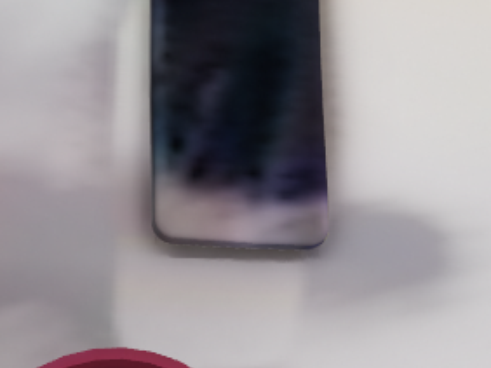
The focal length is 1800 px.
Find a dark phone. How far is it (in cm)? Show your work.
Location: (244, 63)
Opposite edges: (149, 82), (321, 79)
Span in the image = sqrt((321 - 149)^2 + (82 - 79)^2) = 172 px
Physical span ≈ 6.8 cm
Distance from the camera = focal length * physical span / span in the image = 1800 * 6.8 / 172 = 71.2 cm
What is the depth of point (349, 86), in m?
0.731
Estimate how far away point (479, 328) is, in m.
0.704
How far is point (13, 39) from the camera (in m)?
0.691
